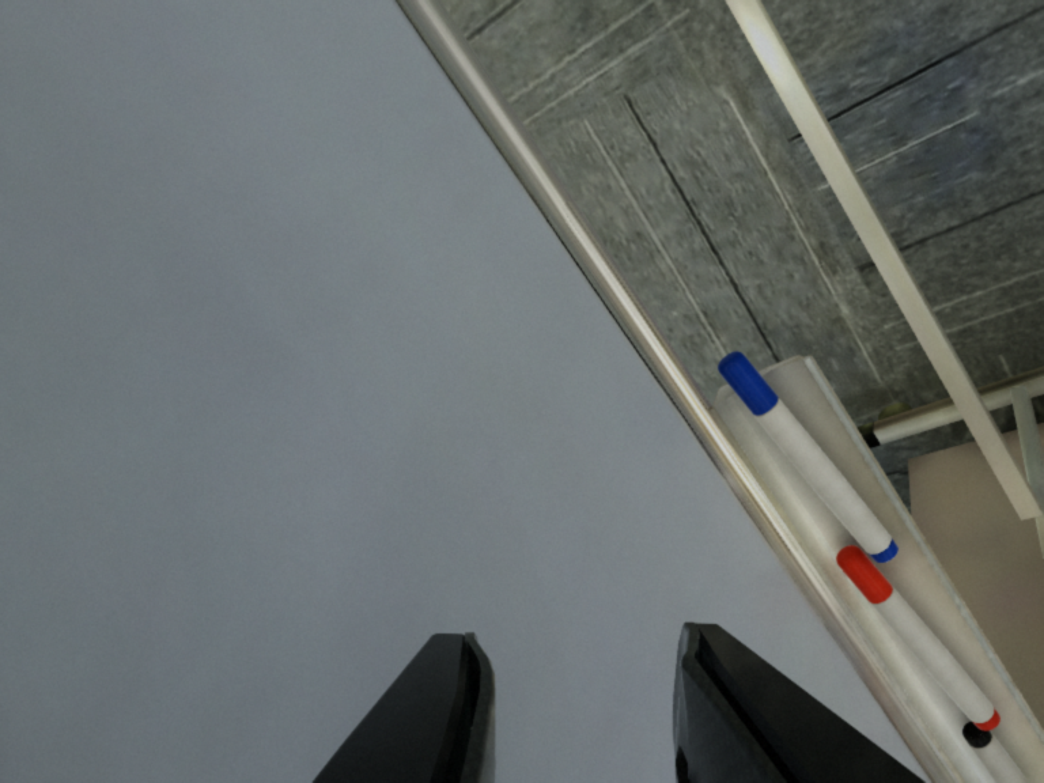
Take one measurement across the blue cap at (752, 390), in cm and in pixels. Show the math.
Actual span ≈ 2.5 cm
Edge pixels: (725, 356), (769, 410)
Span in pixels = √((769 - 725)² + (410 - 356)²) = 70 px
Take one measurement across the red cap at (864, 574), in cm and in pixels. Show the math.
Actual span ≈ 2.5 cm
Edge pixels: (842, 549), (886, 600)
Span in pixels = √((886 - 842)² + (600 - 549)²) = 67 px
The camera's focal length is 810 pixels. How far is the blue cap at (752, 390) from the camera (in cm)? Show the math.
Distance from the camera = focal length · actual span / span in pixels = 810 · 2.5 / 70 = 28.9 cm
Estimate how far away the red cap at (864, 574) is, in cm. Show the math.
Distance from the camera = focal length · actual span / span in pixels = 810 · 2.5 / 67 = 30.2 cm
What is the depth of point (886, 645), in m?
0.333
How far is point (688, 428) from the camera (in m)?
0.287
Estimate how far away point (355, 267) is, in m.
0.191
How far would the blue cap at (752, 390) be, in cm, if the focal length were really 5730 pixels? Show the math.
Distance from the camera = focal length · actual span / span in pixels = 5730 · 2.5 / 70 = 204.6 cm
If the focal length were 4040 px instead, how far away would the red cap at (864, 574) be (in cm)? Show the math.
Distance from the camera = focal length · actual span / span in pixels = 4040 · 2.5 / 67 = 150.7 cm
